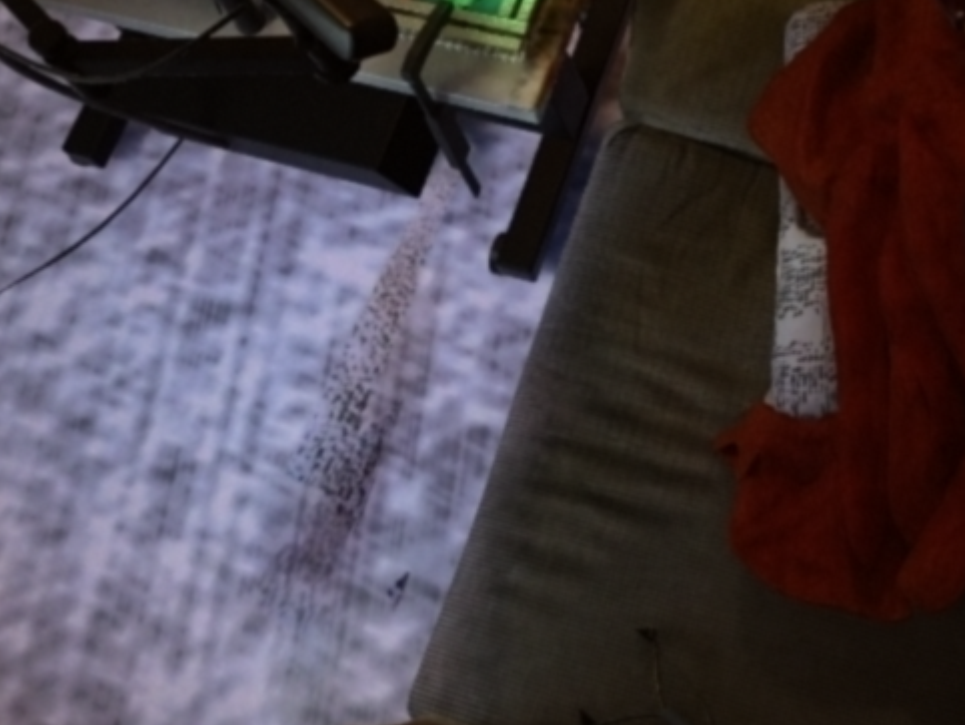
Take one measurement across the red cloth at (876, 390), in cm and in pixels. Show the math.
Actual span ≈ 68.2 cm
Edges: (820, 30), (912, 617)
Span in the image = √((912 - 820)² + (617 - 30)²) = 594 px
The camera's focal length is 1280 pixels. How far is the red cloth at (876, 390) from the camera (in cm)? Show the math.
Distance from the camera = focal length · actual span / span in the image = 1280 · 68.2 / 594 = 147.0 cm
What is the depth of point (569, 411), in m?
1.604
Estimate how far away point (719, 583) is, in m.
1.518
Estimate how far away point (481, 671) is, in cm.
149.9
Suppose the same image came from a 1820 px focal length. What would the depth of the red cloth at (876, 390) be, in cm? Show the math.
Distance from the camera = focal length · actual span / span in the image = 1820 · 68.2 / 594 = 209.0 cm
